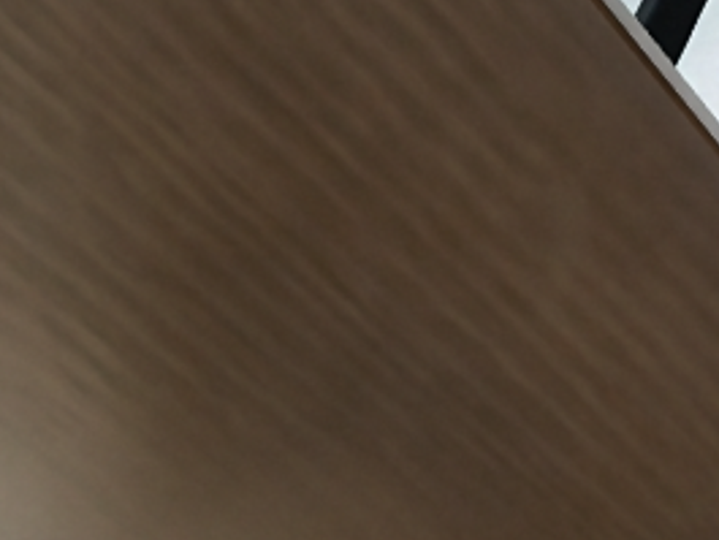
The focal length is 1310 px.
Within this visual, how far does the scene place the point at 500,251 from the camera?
127 millimetres

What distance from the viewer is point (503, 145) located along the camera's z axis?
0.121 m

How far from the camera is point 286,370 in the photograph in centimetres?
13.4

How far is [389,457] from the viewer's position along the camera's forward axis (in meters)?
0.140

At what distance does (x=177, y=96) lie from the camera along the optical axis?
0.119m

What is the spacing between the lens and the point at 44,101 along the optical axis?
11.9cm

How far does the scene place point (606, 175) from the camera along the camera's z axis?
0.122 meters

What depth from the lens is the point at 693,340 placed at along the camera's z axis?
13.2 centimetres

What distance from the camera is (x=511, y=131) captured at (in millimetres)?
120
